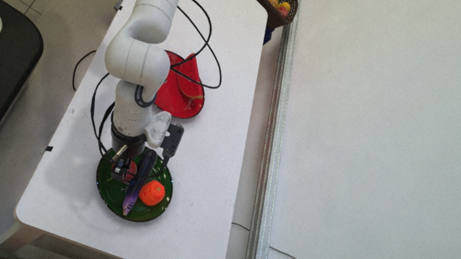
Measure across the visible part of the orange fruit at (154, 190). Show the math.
Real span ≈ 6.9 cm
Opposite edges: (143, 202), (161, 184)
Apparent span = sqrt((161 - 143)^2 + (202 - 184)^2) = 25 px
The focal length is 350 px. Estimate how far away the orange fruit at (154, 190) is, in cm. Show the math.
Distance = focal length * real span / apparent span = 350 * 6.9 / 25 = 96.6 cm
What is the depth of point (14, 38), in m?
1.174
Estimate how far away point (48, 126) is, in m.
1.404
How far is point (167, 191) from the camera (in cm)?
101.0
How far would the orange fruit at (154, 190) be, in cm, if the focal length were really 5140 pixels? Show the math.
Distance = focal length * real span / apparent span = 5140 * 6.9 / 25 = 1418.6 cm
